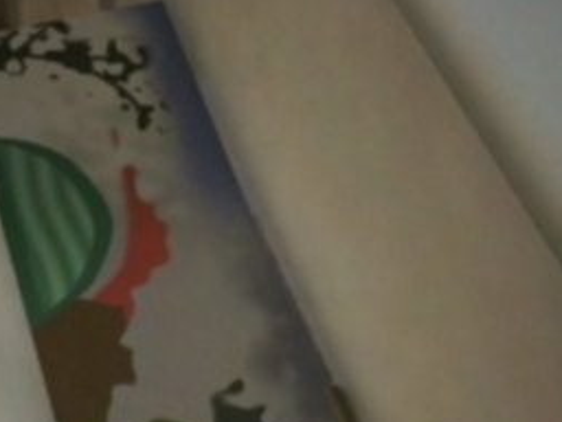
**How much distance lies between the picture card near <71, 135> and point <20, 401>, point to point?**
9.3 cm

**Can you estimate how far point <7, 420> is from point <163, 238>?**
7.4 cm

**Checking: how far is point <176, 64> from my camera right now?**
37.6 cm

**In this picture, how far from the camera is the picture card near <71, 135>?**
35.4 cm

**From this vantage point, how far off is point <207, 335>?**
32.1 cm

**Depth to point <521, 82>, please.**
16.7 cm

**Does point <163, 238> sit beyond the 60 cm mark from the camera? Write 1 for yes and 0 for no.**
0

